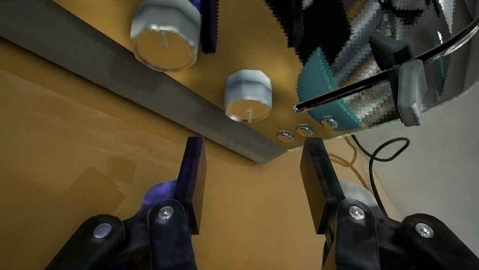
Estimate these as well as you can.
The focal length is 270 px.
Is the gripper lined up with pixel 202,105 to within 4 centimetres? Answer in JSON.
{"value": true}

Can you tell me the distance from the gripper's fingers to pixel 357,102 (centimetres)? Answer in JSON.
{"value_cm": 7.7}

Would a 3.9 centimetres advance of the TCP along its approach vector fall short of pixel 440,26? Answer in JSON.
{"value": false}

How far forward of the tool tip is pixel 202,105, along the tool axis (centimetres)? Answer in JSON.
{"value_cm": 4.1}

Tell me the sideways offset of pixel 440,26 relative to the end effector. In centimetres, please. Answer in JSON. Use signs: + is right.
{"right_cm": 8.0}

